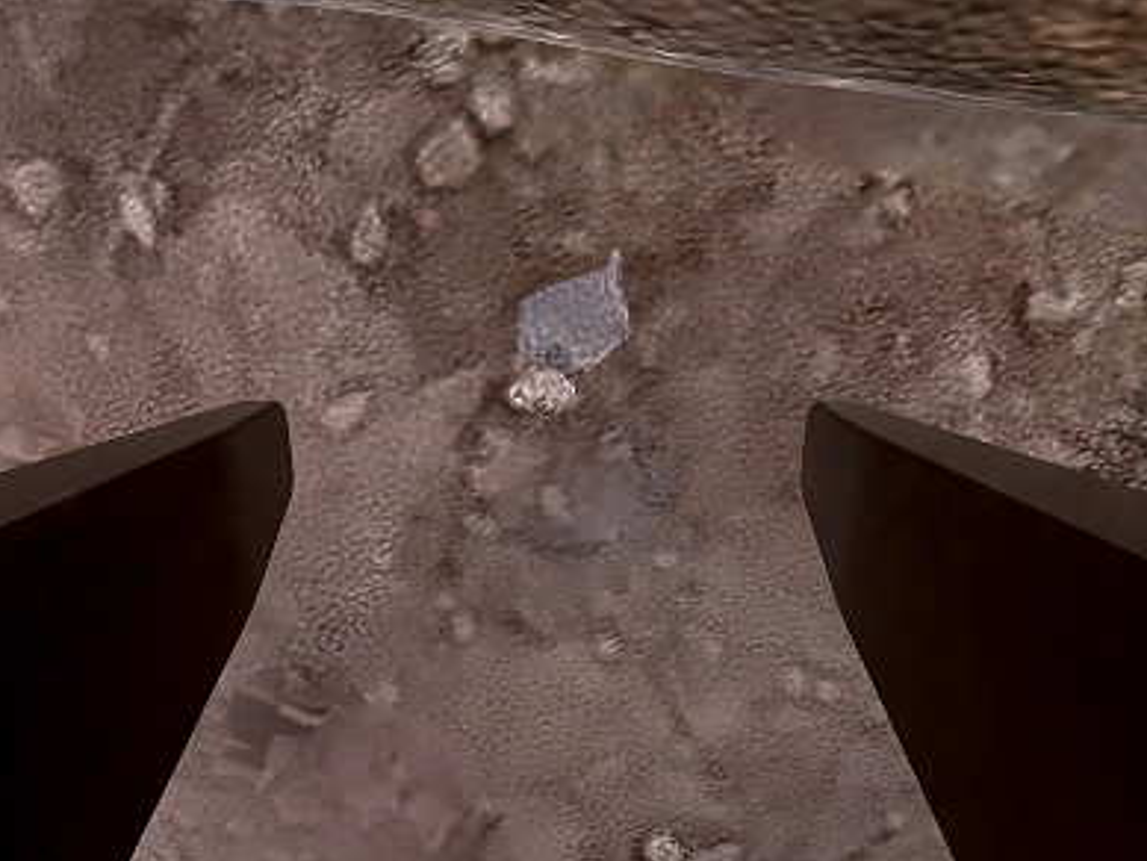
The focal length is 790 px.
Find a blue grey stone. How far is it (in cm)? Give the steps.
Location: (558, 337)
Edge pixels: (522, 353), (626, 298)
Span in pixels = √((626 - 522)² + (353 - 298)²) = 118 px
True span ≈ 2.2 cm
Distance from the camera = focal length × true span / span in pixels = 790 × 2.2 / 118 = 14.7 cm
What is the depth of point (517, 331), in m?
0.148
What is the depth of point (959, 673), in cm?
5.5
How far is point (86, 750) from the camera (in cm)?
5.2
